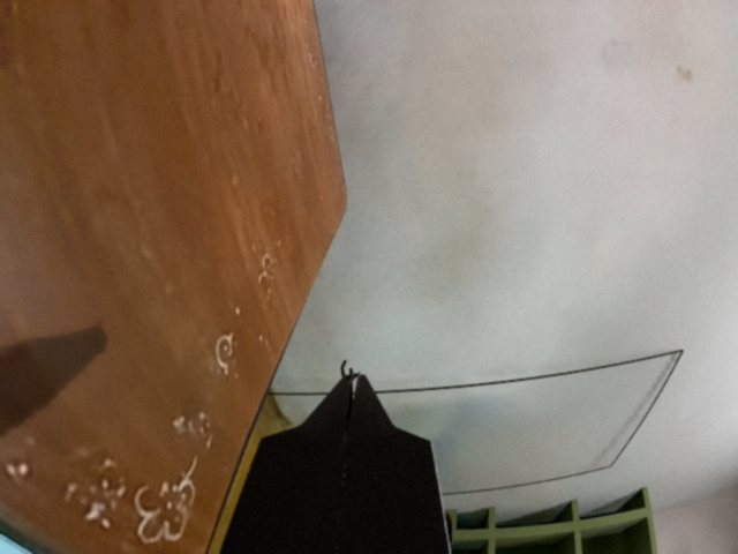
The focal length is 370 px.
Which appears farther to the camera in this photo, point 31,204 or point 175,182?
point 175,182

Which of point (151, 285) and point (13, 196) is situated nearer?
point (13, 196)

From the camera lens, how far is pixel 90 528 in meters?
0.077

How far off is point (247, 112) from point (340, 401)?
0.195 m

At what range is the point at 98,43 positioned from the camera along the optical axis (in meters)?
0.086

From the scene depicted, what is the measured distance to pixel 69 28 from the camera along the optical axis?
0.072 metres

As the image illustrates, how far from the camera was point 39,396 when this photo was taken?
7.2 centimetres

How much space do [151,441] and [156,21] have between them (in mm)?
175

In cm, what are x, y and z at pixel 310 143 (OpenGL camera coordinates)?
(-5.2, 11.9, -31.1)

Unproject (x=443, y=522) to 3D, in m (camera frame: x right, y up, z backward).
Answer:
(0.008, -0.028, -0.034)

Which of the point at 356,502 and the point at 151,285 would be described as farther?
the point at 151,285

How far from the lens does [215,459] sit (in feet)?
0.515

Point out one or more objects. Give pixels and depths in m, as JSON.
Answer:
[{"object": "clear glass pane", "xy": [496, 455], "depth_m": 0.783}]

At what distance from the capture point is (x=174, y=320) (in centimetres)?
14.0

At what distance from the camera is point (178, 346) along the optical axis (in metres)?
0.141

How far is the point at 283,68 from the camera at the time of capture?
0.808 ft

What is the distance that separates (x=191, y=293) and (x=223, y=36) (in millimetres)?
143

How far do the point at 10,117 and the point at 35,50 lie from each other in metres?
0.024
